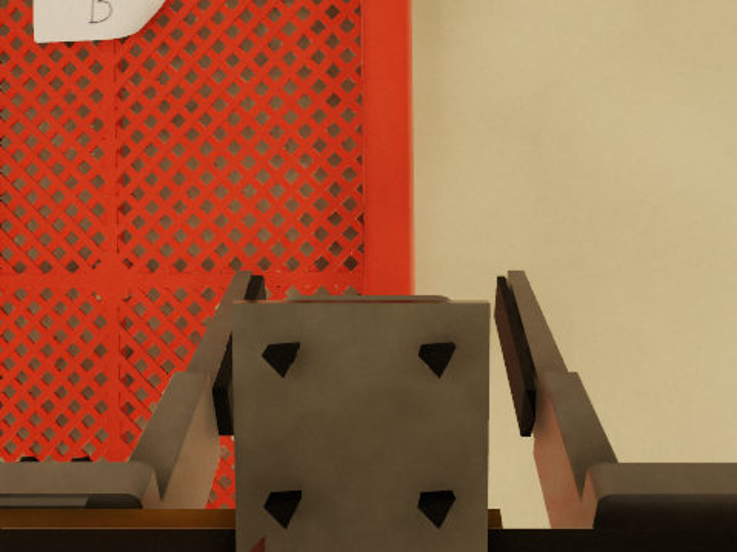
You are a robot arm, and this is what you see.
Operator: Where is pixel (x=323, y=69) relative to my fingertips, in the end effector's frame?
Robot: Go 2.5 centimetres left, 2.3 centimetres up and 13.8 centimetres forward.
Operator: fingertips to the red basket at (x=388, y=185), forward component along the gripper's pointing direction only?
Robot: About 3.0 centimetres.
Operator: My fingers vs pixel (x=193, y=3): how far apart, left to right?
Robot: It's 8.0 centimetres left.
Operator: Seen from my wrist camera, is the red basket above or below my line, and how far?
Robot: You need 1.8 centimetres up.
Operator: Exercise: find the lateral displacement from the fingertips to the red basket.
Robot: Best guess: 0.2 centimetres right.
